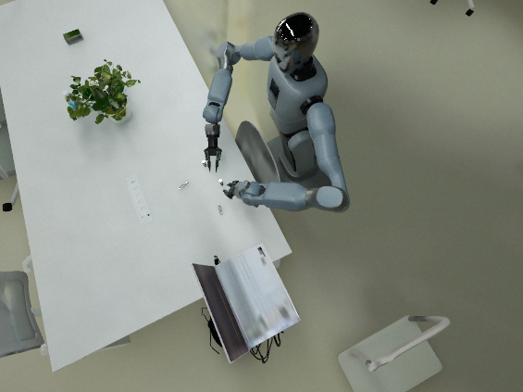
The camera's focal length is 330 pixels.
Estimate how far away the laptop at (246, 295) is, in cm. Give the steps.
Physical size ≈ 35.8 cm
Opposite edges: (231, 257), (264, 340)
Size in the image = √((264 − 231)² + (340 − 257)²) = 89 px
Distance from the camera = focal length × physical size ÷ size in the image = 330 × 35.8 ÷ 89 = 132.7 cm
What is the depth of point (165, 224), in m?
1.712
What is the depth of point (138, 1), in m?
2.380
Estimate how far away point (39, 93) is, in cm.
208.5
